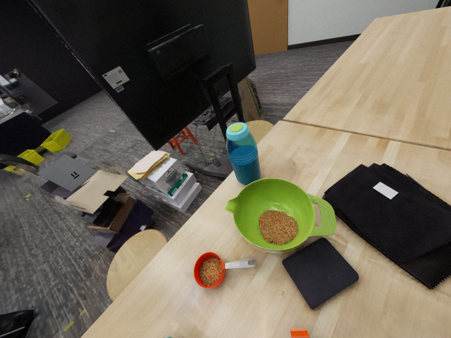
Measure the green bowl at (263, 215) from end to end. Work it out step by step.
True span ≈ 20.9 cm
Endpoints: (237, 229), (318, 197)
Span in the image = √((318 - 237)² + (229 - 197)²) = 87 px
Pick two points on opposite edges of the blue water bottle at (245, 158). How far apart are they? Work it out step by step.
True span ≈ 8.7 cm
Endpoints: (231, 163), (258, 155)
Span in the image = √((258 - 231)² + (163 - 155)²) = 28 px
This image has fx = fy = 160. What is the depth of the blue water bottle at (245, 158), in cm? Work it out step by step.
Depth = focal length · true span / span in the image = 160 · 8.7 / 28 = 49.7 cm
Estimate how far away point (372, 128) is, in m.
0.577
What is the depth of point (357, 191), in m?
0.411
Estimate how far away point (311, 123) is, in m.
0.685
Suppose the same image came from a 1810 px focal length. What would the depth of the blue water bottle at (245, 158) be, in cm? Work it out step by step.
Depth = focal length · true span / span in the image = 1810 · 8.7 / 28 = 562.4 cm
